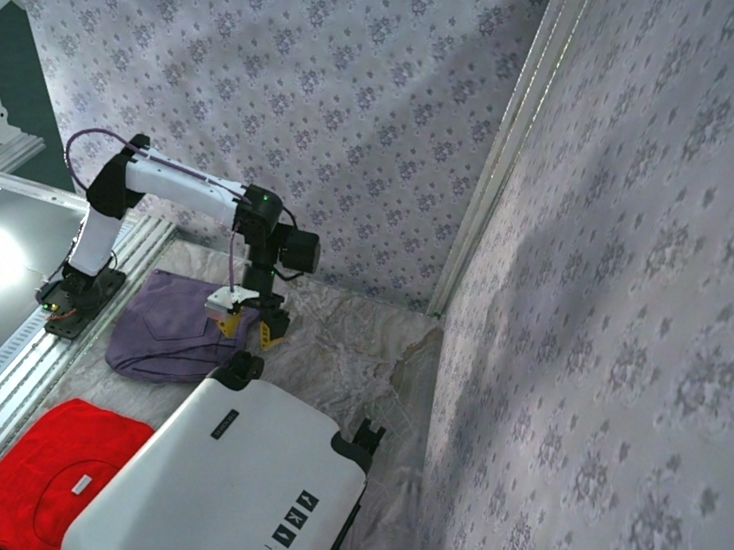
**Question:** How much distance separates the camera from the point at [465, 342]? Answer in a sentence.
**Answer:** By my estimate, the point at [465, 342] is 38.2 inches from the camera.

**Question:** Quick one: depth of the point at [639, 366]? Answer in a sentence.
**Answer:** The estimated depth of the point at [639, 366] from the camera is 13.8 inches.

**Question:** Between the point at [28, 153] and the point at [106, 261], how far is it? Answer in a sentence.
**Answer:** The direct distance between the point at [106, 261] and the point at [28, 153] works out to 28.0 inches.

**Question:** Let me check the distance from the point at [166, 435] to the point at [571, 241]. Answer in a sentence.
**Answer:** The straight-line distance between the point at [166, 435] and the point at [571, 241] is 24.2 inches.

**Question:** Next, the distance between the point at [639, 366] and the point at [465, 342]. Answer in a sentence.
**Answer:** The distance of the point at [639, 366] from the point at [465, 342] is about 24.6 inches.

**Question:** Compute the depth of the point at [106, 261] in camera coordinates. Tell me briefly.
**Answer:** The point at [106, 261] is at a depth of 40.4 inches.

